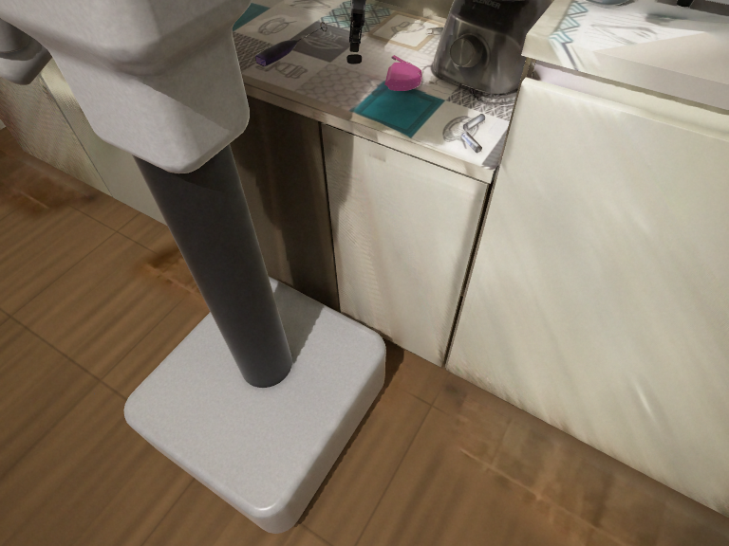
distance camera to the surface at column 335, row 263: 127.5 centimeters.
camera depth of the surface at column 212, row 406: 112.7 centimeters.
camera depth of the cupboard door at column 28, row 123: 173.2 centimeters.
